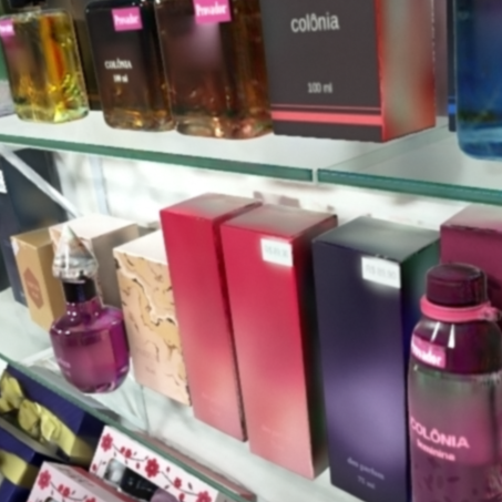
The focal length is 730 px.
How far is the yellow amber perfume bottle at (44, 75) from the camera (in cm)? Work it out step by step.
Physical size ≈ 7.4 cm
Edge pixels: (31, 12), (54, 124)
Size in pixels = sqrt((54 - 31)^2 + (124 - 12)^2) = 114 px
Distance from the camera = focal length * physical size / size in pixels = 730 * 7.4 / 114 = 47.4 cm
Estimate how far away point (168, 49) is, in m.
0.389
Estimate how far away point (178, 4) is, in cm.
37.1
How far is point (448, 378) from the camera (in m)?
0.307
